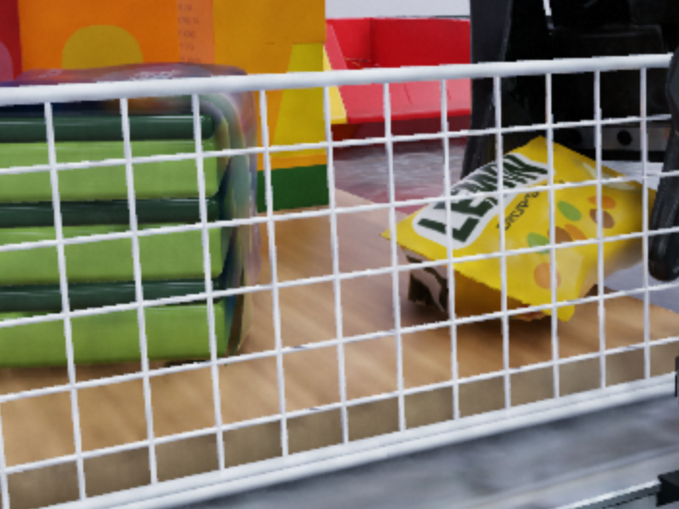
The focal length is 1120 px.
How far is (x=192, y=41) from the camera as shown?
434mm

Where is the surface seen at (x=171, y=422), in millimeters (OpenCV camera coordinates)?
(-33, 33, 228)

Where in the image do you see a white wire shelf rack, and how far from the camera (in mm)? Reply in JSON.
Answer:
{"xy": [43, 469], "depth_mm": 212}

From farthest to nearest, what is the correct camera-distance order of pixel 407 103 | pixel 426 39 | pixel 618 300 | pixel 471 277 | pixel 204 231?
pixel 426 39
pixel 407 103
pixel 618 300
pixel 471 277
pixel 204 231

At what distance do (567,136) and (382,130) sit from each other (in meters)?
0.29

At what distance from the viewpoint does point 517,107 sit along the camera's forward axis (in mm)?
359

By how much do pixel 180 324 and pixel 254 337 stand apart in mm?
28

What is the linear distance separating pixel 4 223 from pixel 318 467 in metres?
0.09

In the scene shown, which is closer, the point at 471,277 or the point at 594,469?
the point at 594,469

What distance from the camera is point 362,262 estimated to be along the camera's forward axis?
1.161ft

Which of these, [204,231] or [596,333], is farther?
[596,333]

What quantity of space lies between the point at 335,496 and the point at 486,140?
0.16 m

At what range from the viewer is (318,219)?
42.2cm

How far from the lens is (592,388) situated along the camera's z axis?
26.0 centimetres

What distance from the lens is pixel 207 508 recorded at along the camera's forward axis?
0.720 feet

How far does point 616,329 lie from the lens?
0.28 meters

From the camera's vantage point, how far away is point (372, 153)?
2.245ft

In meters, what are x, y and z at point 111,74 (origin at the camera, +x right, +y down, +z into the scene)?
(-0.065, -0.051, 0.323)
